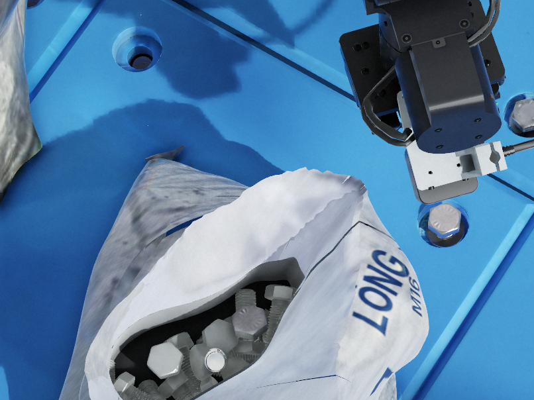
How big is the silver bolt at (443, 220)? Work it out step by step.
Physical size ~ 2.8 cm
Opposite edges: (441, 238), (447, 202)
Apparent size = sqrt((447 - 441)**2 + (238 - 202)**2) = 36 px
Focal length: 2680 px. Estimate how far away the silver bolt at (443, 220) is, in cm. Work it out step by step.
Distance from the camera = focal length * physical size / apparent size = 2680 * 2.8 / 36 = 208.4 cm
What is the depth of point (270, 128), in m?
2.111
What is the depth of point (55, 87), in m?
2.137
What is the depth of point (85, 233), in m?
2.089
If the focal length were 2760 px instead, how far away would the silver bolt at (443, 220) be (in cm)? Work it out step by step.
Distance from the camera = focal length * physical size / apparent size = 2760 * 2.8 / 36 = 214.7 cm
